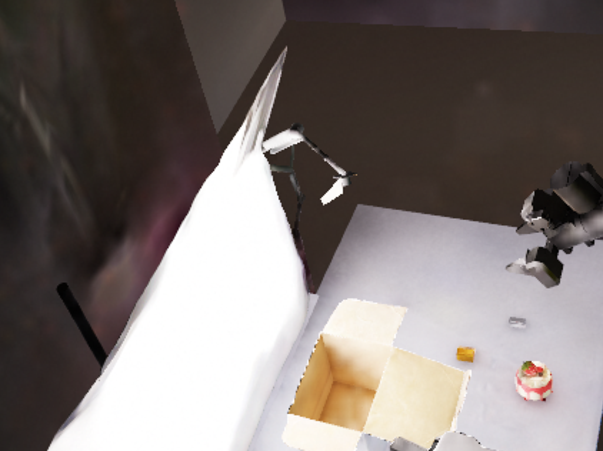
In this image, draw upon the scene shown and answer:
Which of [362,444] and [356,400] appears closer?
[362,444]

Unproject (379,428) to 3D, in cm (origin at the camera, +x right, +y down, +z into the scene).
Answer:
(12.9, 34.1, 149.9)

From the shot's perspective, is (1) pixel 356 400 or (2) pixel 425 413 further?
(1) pixel 356 400

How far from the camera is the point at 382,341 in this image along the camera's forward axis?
1.61m

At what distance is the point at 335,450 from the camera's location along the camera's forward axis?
58.25 inches

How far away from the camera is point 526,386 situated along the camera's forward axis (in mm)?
1645

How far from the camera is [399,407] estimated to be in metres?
1.52

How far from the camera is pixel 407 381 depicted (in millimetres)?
1558

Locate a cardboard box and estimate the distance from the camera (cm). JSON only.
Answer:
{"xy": [347, 416], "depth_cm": 170.8}

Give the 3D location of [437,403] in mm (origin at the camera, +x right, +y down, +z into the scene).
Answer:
(231, 303, 1535)

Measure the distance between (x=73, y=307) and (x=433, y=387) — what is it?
27.37 inches

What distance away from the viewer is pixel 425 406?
1530 mm

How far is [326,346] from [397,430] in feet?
0.80

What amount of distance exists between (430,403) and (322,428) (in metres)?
0.19

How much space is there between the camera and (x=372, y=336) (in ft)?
5.35

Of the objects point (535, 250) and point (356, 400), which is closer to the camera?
point (535, 250)

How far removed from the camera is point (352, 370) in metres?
1.71

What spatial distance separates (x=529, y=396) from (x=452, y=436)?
0.41 meters
